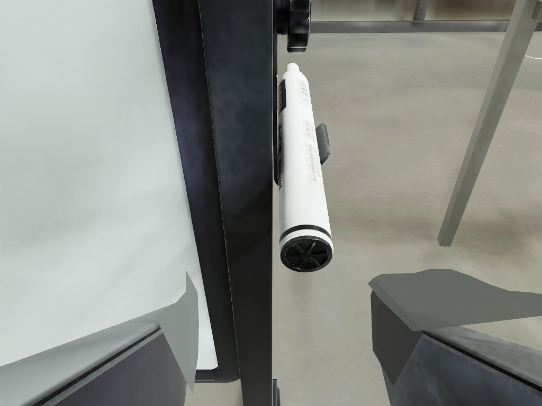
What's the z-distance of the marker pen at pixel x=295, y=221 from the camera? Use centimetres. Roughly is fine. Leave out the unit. 11
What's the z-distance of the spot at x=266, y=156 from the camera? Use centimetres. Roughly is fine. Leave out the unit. 13
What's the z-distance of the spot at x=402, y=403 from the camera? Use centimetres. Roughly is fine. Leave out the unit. 7
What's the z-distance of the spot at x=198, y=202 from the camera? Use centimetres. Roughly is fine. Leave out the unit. 16
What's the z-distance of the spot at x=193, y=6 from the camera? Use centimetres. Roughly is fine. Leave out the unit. 12
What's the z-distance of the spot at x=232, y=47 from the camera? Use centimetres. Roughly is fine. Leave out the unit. 11
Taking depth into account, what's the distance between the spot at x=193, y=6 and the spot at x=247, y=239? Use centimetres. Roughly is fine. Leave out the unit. 9
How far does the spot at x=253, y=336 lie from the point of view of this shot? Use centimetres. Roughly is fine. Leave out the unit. 21
